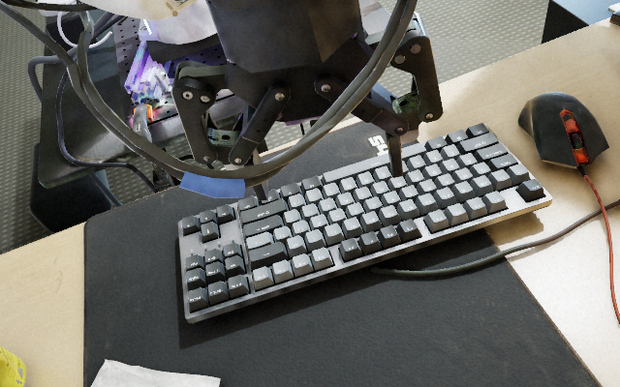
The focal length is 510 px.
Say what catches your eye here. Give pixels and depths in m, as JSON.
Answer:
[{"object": "black mouse", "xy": [584, 138], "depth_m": 0.524}, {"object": "keyboard cable", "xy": [487, 260], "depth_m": 0.468}]

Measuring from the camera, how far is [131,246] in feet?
1.866

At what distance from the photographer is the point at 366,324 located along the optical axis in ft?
1.491

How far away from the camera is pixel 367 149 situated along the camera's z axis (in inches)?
23.80

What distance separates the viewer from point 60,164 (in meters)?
0.735

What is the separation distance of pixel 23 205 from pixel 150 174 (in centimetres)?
47.3

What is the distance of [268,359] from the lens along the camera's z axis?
0.449 meters

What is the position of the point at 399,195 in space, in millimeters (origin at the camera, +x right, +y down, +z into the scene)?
(91, 2, 517)

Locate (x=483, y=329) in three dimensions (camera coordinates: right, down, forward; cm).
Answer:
(14.7, 11.5, 43.2)

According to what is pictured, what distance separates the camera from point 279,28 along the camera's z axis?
0.229 metres

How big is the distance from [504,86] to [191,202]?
411 mm

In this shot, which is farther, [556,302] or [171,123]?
[171,123]

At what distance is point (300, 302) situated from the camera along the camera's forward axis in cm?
48.2

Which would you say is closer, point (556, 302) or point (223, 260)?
point (556, 302)

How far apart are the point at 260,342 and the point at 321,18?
0.318 metres

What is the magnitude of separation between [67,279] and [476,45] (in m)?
1.829

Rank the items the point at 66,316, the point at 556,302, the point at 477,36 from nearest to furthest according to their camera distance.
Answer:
the point at 556,302, the point at 66,316, the point at 477,36

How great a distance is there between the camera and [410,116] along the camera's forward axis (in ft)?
0.995
